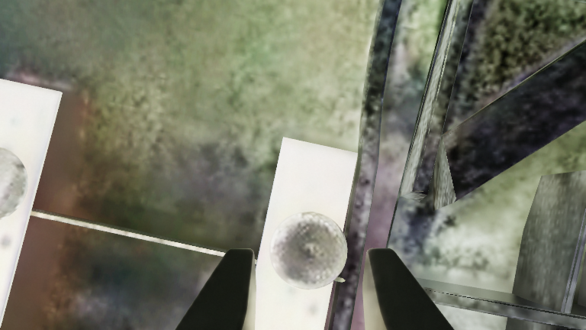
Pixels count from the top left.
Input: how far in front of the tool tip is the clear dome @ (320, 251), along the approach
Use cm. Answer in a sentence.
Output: Moving straight along its axis, the tool tip reaches the level of the clear dome @ (320, 251) after 1.2 centimeters.
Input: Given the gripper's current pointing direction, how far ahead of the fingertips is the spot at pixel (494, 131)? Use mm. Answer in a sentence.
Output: Only counting the approach direction, the spot at pixel (494, 131) is forward of the fingertip plane by 34 millimeters.
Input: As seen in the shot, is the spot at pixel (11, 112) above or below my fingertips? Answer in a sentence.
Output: In the shot, the spot at pixel (11, 112) is above the fingertips.
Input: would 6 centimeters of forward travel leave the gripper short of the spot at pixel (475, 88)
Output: no
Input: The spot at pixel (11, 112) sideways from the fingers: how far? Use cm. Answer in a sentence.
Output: The left-right offset of the spot at pixel (11, 112) with respect to the end effector is 6.3 centimeters left.
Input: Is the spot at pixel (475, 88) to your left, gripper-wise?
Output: no
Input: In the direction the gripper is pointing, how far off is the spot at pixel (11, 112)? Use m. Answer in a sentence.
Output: Measured along the approach axis, the fingertips are short of the spot at pixel (11, 112) by 0.038 meters.
